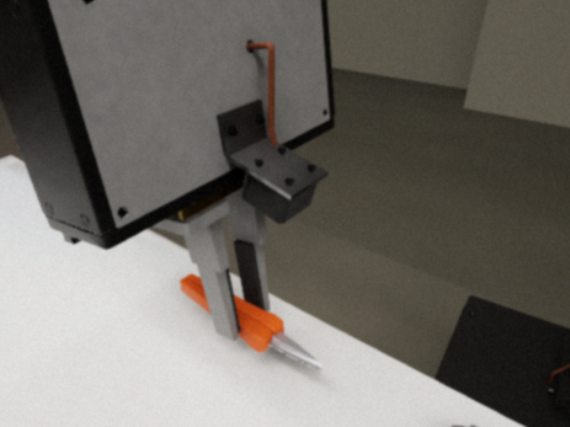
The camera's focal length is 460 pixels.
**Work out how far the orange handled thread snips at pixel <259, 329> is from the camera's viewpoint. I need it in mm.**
243

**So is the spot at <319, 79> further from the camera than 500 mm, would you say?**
No

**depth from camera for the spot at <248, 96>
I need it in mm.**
198

